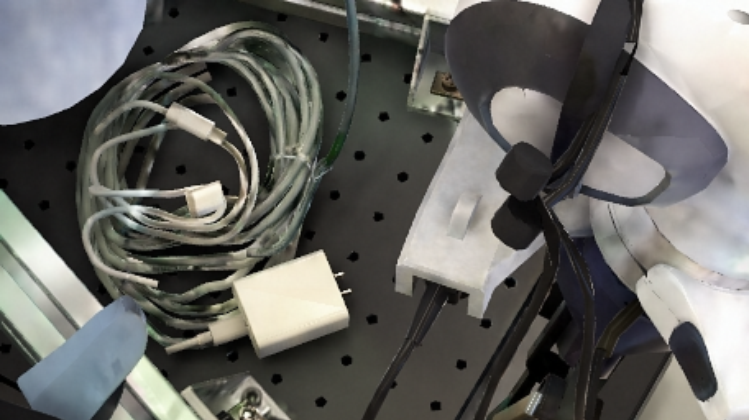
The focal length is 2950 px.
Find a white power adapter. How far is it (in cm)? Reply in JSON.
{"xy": [316, 310], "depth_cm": 144.6}
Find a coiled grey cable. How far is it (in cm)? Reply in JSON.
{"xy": [128, 225], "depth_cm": 145.7}
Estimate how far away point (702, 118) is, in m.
1.06
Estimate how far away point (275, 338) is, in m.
1.44
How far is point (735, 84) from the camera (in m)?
1.05
